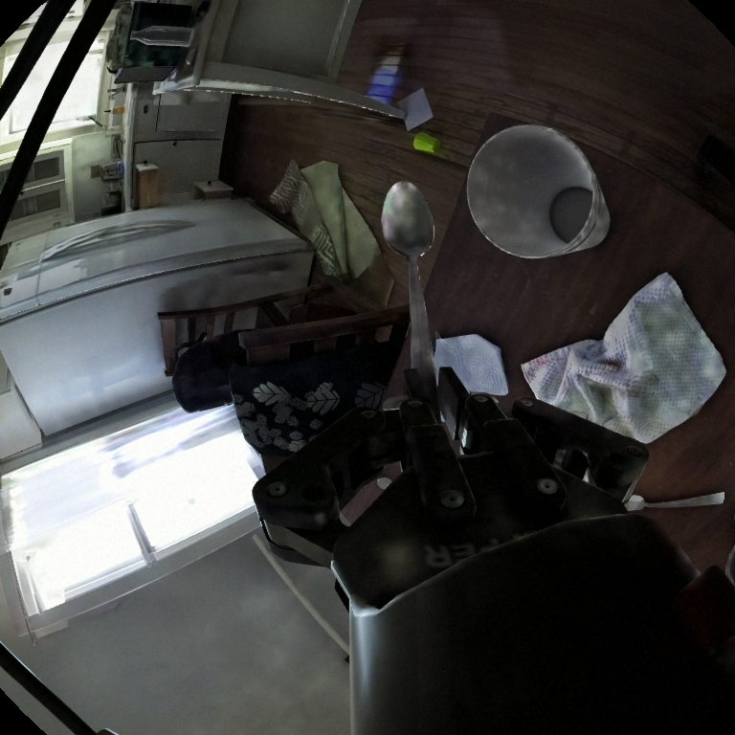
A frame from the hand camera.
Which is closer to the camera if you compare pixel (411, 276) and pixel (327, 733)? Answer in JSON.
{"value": "pixel (411, 276)"}
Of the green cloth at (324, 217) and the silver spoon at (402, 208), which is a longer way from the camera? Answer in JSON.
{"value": "green cloth"}
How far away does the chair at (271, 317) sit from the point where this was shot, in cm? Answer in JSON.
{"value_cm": 150.6}
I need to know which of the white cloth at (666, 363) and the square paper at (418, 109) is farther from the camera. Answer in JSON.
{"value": "square paper"}
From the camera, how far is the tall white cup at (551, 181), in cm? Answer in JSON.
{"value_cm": 26.0}
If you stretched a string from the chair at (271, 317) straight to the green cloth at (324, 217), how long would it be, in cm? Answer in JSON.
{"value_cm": 61.8}
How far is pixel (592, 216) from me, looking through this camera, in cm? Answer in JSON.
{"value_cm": 15.1}
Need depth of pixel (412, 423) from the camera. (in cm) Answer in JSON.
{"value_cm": 11.4}
